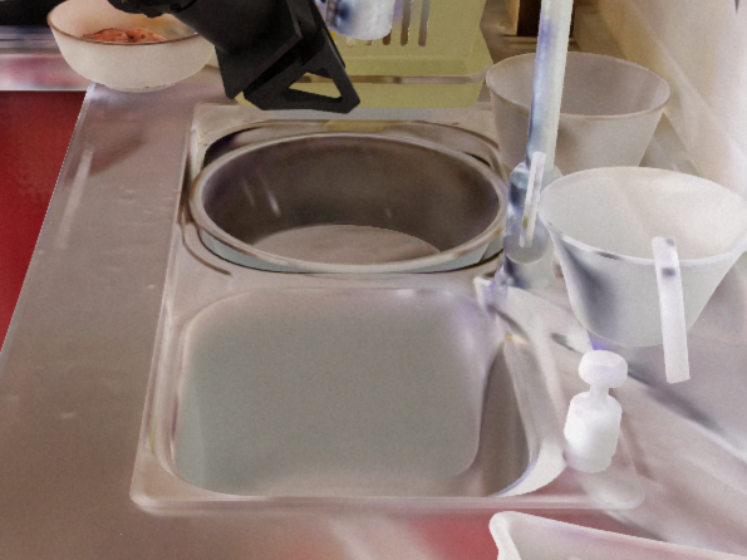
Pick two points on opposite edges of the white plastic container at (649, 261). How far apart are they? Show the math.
Actual size: about 14.8 cm
Opposite edges: (537, 206), (713, 293)
Size in pixels = sqrt((713 - 537)^2 + (293 - 206)^2) = 196 px
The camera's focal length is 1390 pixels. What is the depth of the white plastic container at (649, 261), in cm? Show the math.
Distance = focal length * actual size / size in pixels = 1390 * 14.8 / 196 = 105.0 cm
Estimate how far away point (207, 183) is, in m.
1.380
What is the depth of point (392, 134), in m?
1.478
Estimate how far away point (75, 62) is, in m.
1.513
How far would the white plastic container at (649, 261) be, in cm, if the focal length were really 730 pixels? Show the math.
Distance = focal length * actual size / size in pixels = 730 * 14.8 / 196 = 55.1 cm
